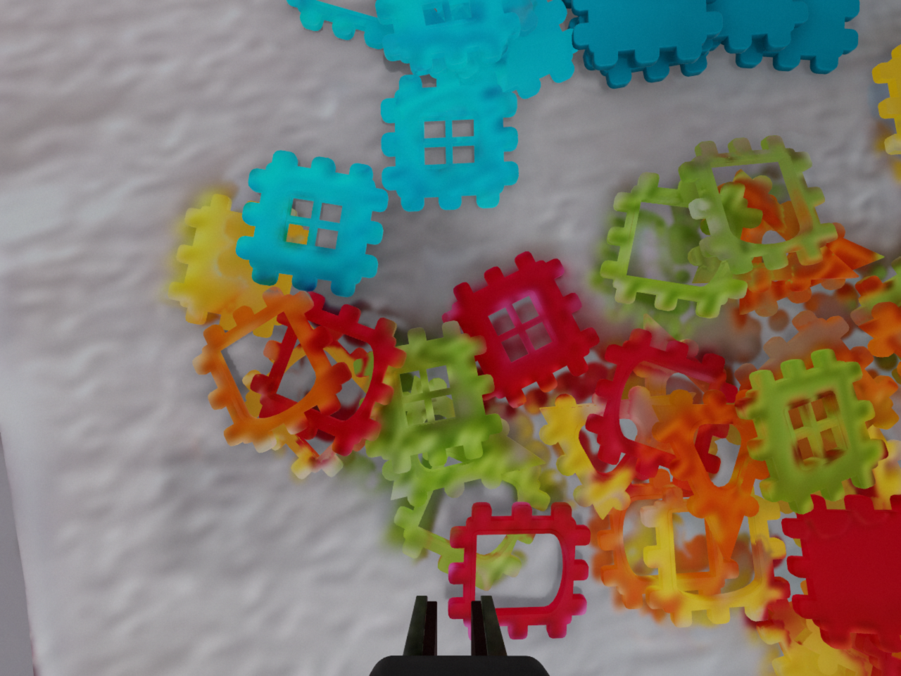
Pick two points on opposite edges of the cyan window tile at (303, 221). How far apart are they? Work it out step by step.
Physical span: about 5.6 cm
Opposite edges: (242, 212), (382, 234)
Span in the image = sqrt((382 - 242)^2 + (234 - 212)^2) = 142 px
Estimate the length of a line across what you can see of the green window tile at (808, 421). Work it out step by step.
Physical span: about 5.5 cm
Opposite edges: (788, 360), (834, 501)
Span in the image = sqrt((834 - 788)^2 + (501 - 360)^2) = 148 px
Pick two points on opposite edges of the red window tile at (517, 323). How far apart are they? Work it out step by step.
Physical span: about 5.5 cm
Opposite edges: (489, 268), (551, 389)
Span in the image = sqrt((551 - 489)^2 + (389 - 268)^2) = 136 px
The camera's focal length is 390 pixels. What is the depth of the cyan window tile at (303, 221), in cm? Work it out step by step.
Depth = focal length * physical span / span in the image = 390 * 5.6 / 142 = 15.4 cm
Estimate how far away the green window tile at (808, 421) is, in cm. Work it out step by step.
Depth = focal length * physical span / span in the image = 390 * 5.5 / 148 = 14.5 cm
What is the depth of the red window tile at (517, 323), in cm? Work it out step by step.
Depth = focal length * physical span / span in the image = 390 * 5.5 / 136 = 15.8 cm
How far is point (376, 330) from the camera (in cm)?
15.1
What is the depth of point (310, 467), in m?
0.157
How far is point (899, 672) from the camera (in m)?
0.143
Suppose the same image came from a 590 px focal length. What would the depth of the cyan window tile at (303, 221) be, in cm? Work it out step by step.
Depth = focal length * physical span / span in the image = 590 * 5.6 / 142 = 23.3 cm
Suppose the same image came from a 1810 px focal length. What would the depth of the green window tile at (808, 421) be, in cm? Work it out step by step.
Depth = focal length * physical span / span in the image = 1810 * 5.5 / 148 = 67.3 cm
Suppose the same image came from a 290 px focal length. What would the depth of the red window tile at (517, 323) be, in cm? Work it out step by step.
Depth = focal length * physical span / span in the image = 290 * 5.5 / 136 = 11.7 cm
